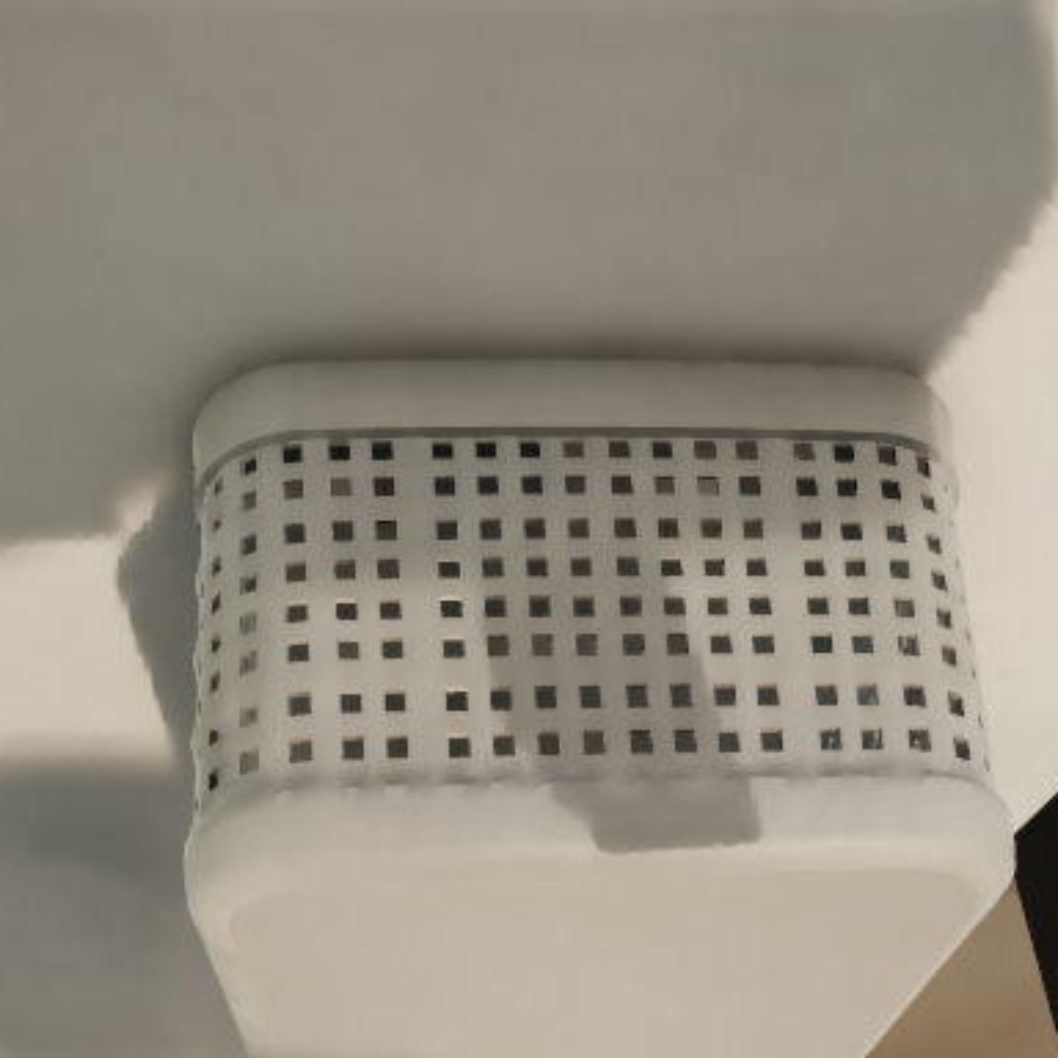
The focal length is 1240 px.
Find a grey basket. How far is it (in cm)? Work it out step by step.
Location: (651, 916)
Opposite edges: (196, 805), (1007, 805)
Size in pixels = 1007 - 196 = 811 px
Actual size ~ 8.1 cm
Distance from the camera = focal length * actual size / size in pixels = 1240 * 8.1 / 811 = 12.4 cm
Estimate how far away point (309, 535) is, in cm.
13.4
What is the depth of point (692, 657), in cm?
13.0
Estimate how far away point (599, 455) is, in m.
0.14
